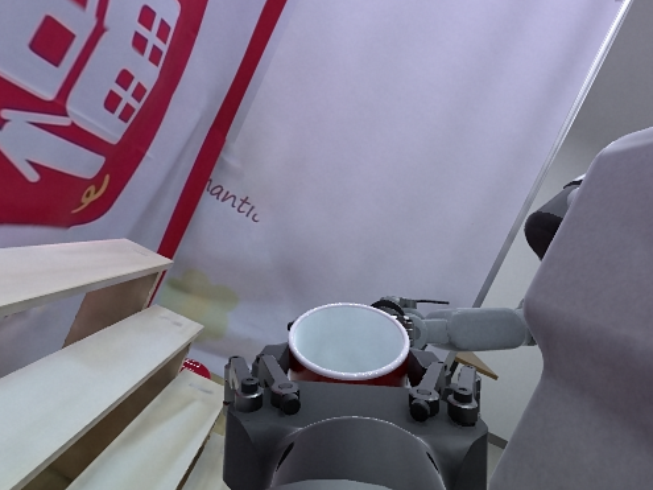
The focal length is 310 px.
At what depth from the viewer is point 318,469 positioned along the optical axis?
0.234 feet

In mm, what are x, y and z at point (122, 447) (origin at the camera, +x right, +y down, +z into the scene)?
(-174, 172, 276)

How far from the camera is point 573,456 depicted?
0.223 m

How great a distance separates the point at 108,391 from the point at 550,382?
354mm

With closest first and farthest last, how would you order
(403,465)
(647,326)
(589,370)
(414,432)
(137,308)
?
(403,465)
(414,432)
(647,326)
(589,370)
(137,308)

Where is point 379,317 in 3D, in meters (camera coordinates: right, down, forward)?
(0.039, 0.054, 0.234)

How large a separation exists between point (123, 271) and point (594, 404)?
0.405m

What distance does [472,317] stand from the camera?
0.552 meters

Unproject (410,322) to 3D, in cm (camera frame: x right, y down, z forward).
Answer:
(9.0, 8.2, 33.4)

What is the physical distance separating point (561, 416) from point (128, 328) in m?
0.397

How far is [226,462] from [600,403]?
0.815ft

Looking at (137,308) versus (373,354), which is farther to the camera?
(137,308)

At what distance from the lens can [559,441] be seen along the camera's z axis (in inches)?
9.29

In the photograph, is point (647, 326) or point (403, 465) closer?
point (403, 465)

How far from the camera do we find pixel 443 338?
0.538 meters

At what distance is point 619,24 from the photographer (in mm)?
651

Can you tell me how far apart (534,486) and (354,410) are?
0.738 feet

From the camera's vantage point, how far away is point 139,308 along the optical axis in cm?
37.5

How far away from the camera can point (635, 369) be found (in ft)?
0.634

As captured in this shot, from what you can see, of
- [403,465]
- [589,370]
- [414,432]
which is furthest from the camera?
[589,370]

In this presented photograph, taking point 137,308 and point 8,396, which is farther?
point 137,308

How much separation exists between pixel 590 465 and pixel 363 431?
0.228 m

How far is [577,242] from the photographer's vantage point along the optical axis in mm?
274
